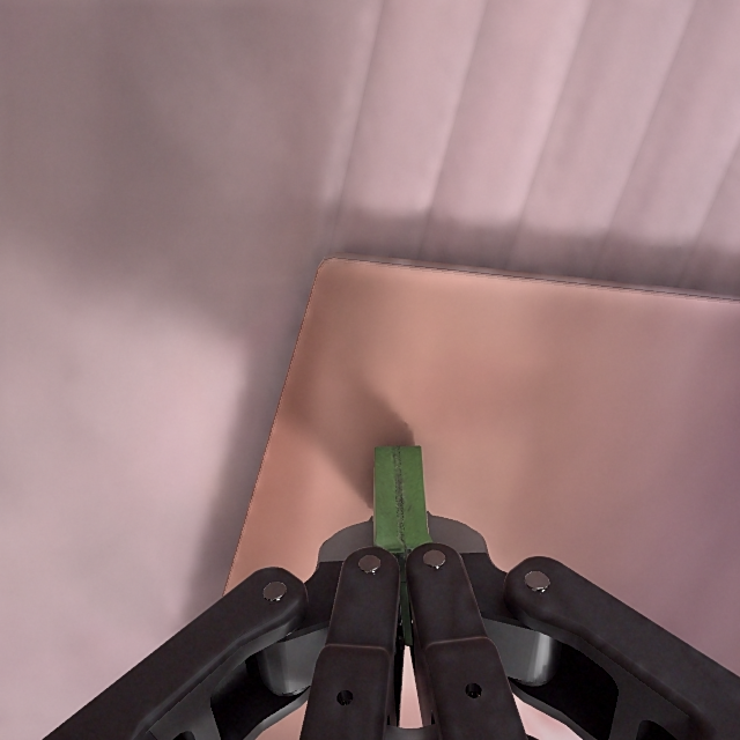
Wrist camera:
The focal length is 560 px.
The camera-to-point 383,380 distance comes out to 14.8 cm.
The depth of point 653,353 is 14.4 cm.
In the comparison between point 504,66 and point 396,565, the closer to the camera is point 396,565.
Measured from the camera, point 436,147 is 13.9 cm away.
